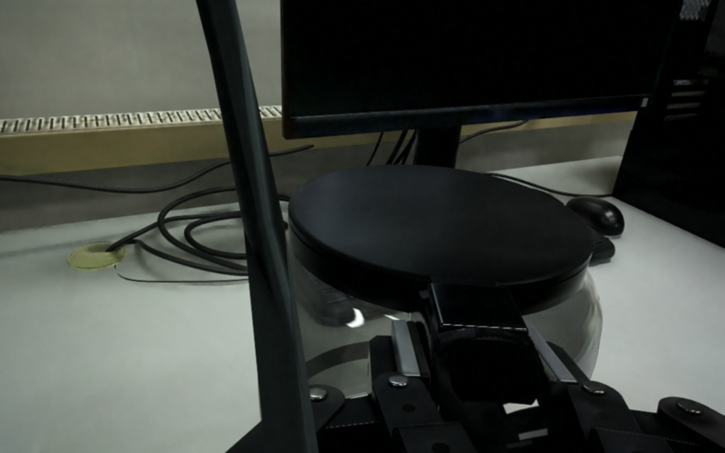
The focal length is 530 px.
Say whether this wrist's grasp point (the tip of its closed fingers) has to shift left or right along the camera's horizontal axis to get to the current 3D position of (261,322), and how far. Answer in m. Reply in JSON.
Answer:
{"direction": "left", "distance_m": 0.039}

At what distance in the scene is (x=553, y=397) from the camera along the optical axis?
0.415 ft

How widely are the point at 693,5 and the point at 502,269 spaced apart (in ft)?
2.851

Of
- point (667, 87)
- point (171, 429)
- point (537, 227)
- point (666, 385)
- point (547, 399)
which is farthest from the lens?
point (667, 87)

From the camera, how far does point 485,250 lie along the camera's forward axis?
18.4 centimetres

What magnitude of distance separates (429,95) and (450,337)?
50.5cm

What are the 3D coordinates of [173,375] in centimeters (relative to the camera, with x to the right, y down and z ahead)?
(-17.1, 13.5, 48.1)

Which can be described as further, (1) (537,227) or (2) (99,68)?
(2) (99,68)

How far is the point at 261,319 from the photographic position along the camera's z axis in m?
0.045

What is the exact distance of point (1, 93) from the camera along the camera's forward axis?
2.160 ft

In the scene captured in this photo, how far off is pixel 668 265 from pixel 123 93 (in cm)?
78.7

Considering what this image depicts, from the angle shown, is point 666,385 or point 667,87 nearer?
point 666,385

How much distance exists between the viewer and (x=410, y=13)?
55.4cm

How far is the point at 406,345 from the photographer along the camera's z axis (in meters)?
0.143

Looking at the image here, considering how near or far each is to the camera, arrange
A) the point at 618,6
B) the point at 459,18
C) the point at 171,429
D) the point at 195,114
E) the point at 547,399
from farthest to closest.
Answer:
the point at 195,114
the point at 618,6
the point at 459,18
the point at 171,429
the point at 547,399

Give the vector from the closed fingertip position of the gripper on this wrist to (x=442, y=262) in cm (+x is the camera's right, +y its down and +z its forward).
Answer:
(-0.4, -2.7, 0.6)

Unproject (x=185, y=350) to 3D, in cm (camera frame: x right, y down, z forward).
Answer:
(-17.1, 11.9, 51.2)

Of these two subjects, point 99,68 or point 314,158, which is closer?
point 99,68

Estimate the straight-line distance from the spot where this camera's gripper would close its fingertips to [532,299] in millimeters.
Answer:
30

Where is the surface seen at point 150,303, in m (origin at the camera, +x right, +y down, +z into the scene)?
(-0.230, 0.083, 0.575)

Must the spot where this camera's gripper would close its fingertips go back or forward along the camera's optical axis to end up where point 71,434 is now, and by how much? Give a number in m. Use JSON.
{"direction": "forward", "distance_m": 0.249}

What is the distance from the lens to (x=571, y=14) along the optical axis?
0.641 m

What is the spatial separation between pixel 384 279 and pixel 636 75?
0.710 meters

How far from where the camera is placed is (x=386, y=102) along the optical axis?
0.586 m

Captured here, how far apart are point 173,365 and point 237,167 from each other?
1.614 ft

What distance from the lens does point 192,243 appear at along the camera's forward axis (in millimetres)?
664

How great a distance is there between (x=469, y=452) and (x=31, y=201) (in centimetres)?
79.6
